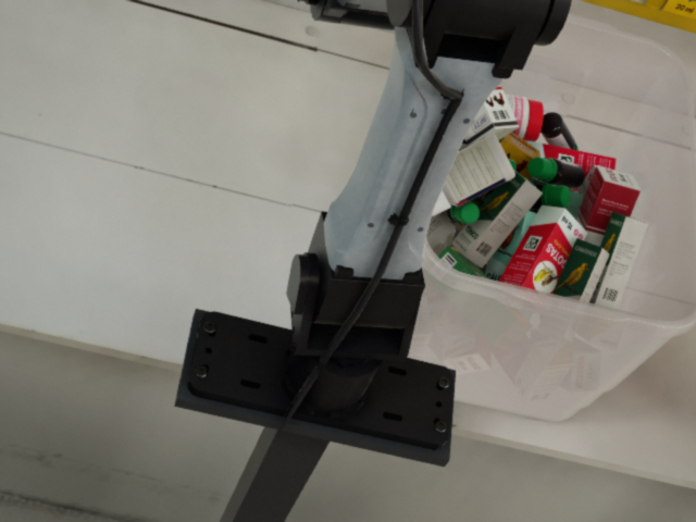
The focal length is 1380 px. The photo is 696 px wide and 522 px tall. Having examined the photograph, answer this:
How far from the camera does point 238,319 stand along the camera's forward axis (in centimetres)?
104.8

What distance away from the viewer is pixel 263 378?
3.364ft

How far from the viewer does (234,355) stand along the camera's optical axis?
1.030m

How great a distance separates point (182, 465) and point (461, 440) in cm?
31.1

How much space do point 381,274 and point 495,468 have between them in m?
0.552

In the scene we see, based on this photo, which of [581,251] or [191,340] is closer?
[191,340]

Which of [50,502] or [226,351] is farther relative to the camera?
[50,502]

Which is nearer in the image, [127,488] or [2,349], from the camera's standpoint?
[2,349]

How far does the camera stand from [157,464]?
4.851 feet

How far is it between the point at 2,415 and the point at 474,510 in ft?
1.666

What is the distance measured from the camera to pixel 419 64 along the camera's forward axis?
0.741m

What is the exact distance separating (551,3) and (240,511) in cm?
59.7

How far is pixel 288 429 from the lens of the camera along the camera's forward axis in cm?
102.8

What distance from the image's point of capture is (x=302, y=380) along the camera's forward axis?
39.45 inches

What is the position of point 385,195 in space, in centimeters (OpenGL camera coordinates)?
(2.4, 4.1, -86.8)

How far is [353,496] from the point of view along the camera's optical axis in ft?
4.893

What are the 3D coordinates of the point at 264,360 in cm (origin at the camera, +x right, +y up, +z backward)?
(-6.2, -7.4, -103.4)
